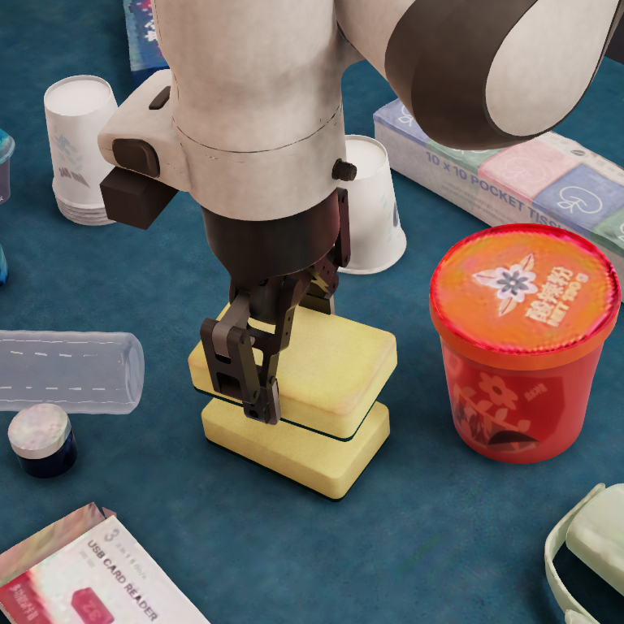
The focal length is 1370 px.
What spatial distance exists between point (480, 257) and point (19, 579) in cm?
35.1

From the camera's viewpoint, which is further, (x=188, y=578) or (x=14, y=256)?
(x=14, y=256)

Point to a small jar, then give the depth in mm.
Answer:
(36, 470), 916 mm

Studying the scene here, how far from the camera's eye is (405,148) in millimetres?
1097

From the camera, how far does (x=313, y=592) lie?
84.4 centimetres

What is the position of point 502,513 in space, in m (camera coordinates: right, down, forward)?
(0.121, 0.129, 0.875)

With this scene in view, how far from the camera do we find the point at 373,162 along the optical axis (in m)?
1.002

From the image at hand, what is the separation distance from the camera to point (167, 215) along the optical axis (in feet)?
3.621

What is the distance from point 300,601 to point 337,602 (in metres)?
0.023

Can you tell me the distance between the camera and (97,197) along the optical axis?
3.558ft

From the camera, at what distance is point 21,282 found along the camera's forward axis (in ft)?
3.482

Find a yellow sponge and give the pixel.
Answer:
(339, 384)

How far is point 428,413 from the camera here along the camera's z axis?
938 mm

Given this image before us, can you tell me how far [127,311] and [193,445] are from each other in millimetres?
145

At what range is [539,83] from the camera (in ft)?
1.970

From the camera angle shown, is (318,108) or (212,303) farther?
(212,303)

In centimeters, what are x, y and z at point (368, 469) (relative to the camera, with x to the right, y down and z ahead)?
(3.7, 10.4, 90.8)

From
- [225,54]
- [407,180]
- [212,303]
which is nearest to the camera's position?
[225,54]

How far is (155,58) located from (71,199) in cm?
17.7
